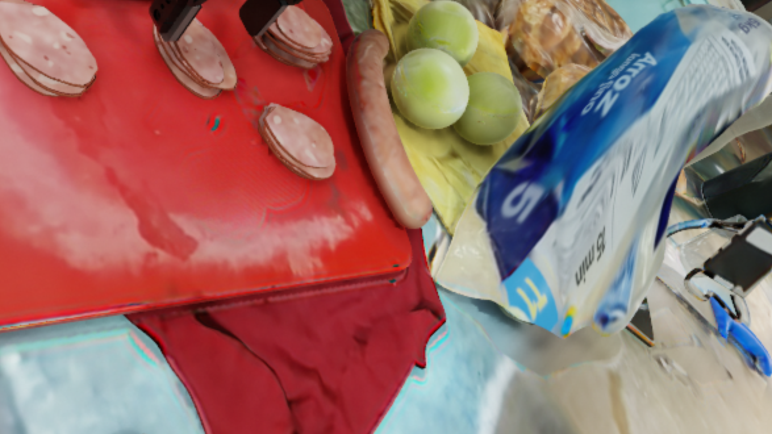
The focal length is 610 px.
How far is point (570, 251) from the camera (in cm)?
50.1
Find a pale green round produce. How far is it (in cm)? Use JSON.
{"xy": [442, 96], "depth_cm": 52.9}
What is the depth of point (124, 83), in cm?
36.9
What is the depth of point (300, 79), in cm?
47.9
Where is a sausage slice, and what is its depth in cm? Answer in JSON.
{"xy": [180, 78], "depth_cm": 39.6}
